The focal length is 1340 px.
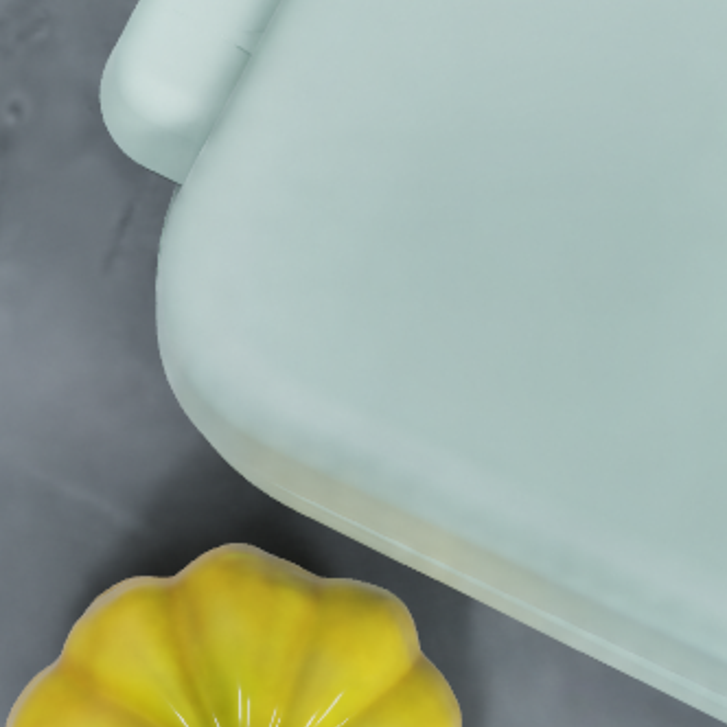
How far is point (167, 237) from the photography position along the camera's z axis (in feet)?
0.667

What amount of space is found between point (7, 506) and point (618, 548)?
136 millimetres

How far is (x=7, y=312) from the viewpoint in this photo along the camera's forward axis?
0.928 feet

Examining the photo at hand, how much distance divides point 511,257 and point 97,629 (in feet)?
0.305

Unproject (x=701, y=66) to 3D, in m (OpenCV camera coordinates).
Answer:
(0.051, -0.045, 0.209)

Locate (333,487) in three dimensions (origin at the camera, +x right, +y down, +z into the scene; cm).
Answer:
(-0.5, 1.9, 20.5)

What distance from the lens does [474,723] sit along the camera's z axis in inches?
10.79

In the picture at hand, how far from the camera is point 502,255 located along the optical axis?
0.200m

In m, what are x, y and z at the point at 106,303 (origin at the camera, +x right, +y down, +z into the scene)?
(-0.055, -0.013, 0.285)

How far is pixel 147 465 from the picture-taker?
0.279 m

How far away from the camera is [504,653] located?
0.278 meters

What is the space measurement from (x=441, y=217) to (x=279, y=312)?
0.092 feet

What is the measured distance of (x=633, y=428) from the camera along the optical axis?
7.73 inches

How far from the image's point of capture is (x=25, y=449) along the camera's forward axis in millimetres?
277

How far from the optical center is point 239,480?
0.918 feet
